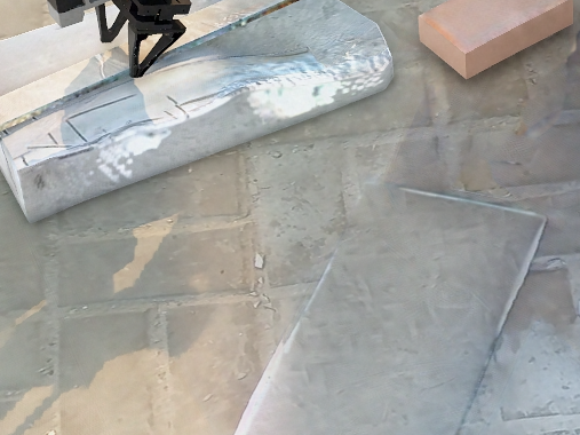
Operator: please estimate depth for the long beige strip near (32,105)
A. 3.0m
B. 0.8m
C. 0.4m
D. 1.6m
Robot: A
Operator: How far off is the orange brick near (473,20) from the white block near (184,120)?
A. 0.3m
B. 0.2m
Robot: A
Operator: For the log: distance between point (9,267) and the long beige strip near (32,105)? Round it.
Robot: 0.2m
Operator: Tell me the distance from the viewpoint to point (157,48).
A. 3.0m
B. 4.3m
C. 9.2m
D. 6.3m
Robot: A
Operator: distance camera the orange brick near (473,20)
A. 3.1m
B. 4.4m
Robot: A
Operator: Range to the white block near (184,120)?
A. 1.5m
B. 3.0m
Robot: B
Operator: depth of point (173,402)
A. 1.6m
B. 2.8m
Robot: B
